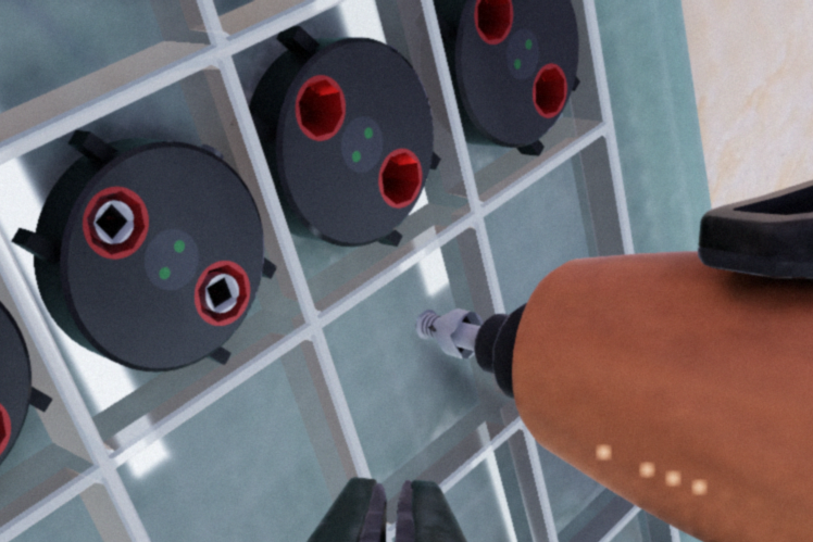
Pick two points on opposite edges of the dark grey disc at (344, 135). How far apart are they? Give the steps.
Actual size ≈ 4.4 cm
Endpoints: (326, 243), (361, 37)
Size in the image = √((361 - 326)² + (243 - 37)²) = 209 px
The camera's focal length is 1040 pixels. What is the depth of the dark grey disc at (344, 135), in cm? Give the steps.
Distance = focal length × actual size / size in the image = 1040 × 4.4 / 209 = 21.9 cm
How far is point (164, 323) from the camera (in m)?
0.20
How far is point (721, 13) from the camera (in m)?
0.34
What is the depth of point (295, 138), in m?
0.21
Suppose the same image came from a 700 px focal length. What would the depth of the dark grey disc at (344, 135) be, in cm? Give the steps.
Distance = focal length × actual size / size in the image = 700 × 4.4 / 209 = 14.7 cm
